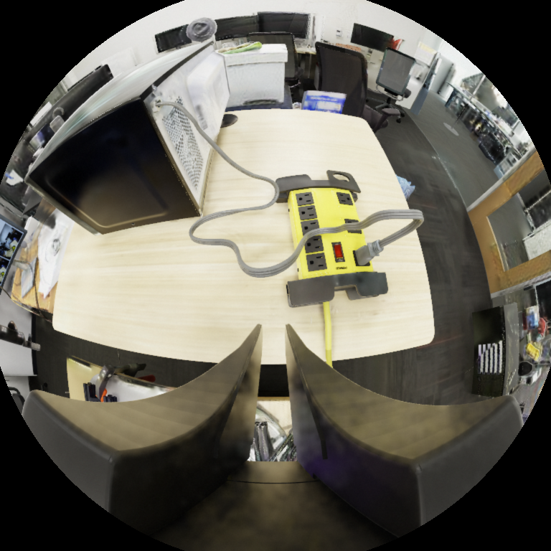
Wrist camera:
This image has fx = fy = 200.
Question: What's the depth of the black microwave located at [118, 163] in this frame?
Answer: 0.177 m

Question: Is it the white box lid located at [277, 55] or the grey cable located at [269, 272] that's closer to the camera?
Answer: the grey cable

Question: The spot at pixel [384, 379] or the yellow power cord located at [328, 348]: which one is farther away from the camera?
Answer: the spot at pixel [384, 379]

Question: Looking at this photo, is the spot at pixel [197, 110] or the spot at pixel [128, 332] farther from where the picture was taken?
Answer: the spot at pixel [128, 332]

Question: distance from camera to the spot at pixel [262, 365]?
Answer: 1.063 m

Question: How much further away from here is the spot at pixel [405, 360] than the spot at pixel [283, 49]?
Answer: 0.654 m

